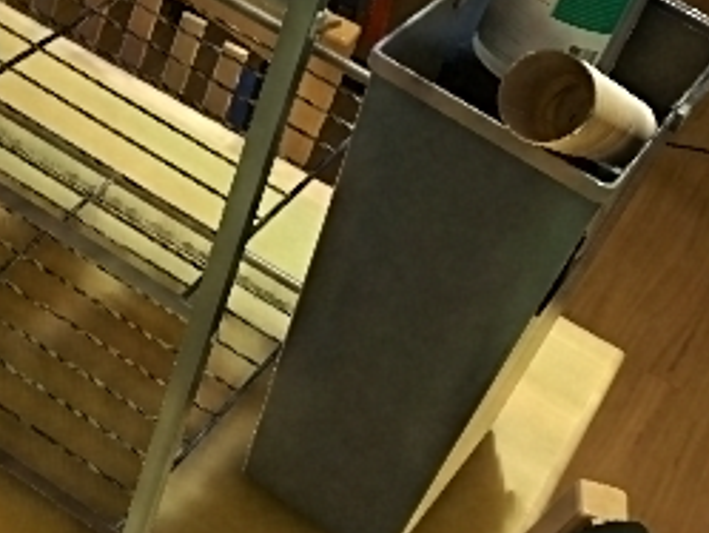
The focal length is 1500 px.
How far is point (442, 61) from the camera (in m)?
0.895
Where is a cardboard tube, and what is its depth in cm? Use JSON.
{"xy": [545, 104], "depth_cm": 79.6}
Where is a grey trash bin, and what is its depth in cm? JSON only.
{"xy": [425, 183], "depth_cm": 80.2}
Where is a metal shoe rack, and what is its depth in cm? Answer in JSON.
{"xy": [243, 203], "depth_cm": 73.9}
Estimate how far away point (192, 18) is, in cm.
135.0
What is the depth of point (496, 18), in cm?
87.6
